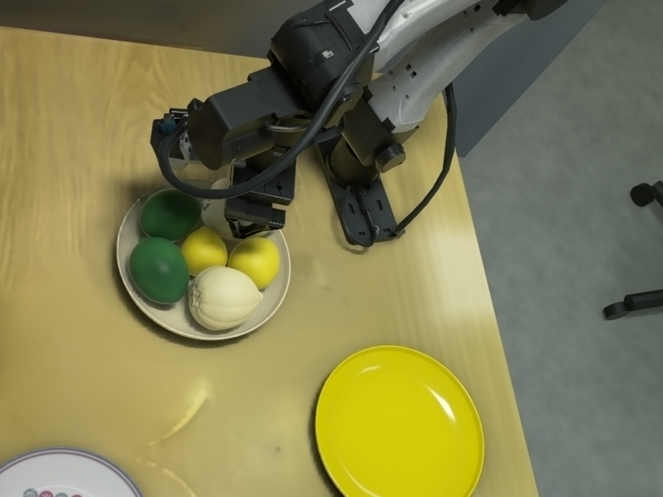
Which is the closer of the two, the green fruit at (160, 279) or the spot at (365, 15)? Use a full sentence.
Depth-wise, of the green fruit at (160, 279) and the spot at (365, 15), the nearer is the spot at (365, 15).
Depth order question: does the spot at (560, 132) come after the yellow plate at (406, 441) going away from the camera? Answer yes or no.
Yes
Distance to the spot at (483, 251) exceeds distance to the spot at (30, 495) by how much? (Unit: centimeters) Use a full sentence.
The spot at (483, 251) sits deeper in the scene than the spot at (30, 495), by 128.1 centimeters.
